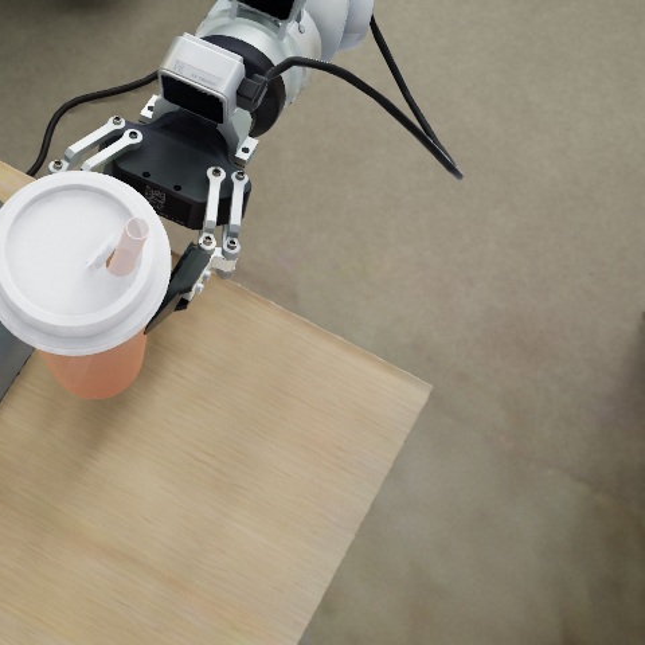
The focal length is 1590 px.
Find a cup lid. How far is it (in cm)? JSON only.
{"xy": [49, 257], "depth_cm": 76.2}
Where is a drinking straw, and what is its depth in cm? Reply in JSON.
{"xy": [121, 264], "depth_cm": 74.9}
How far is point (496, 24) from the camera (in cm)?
182.6
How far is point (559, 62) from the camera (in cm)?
180.9
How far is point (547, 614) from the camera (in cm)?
162.1
